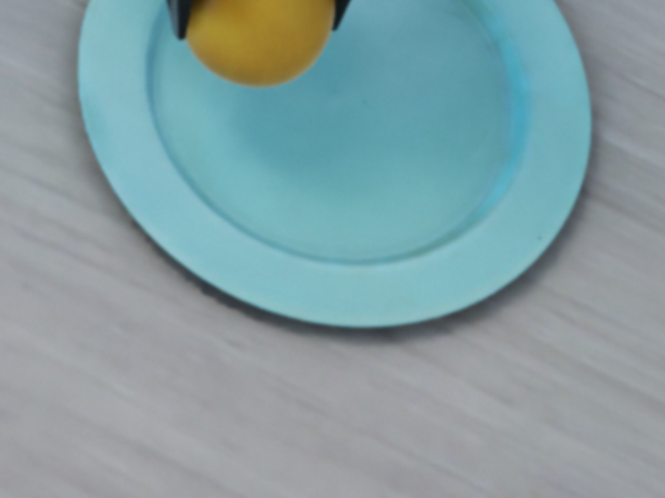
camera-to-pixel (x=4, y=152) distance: 1.32 metres.
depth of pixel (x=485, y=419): 1.30 metres.
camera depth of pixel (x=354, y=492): 1.27 metres.
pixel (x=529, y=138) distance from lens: 1.36 metres.
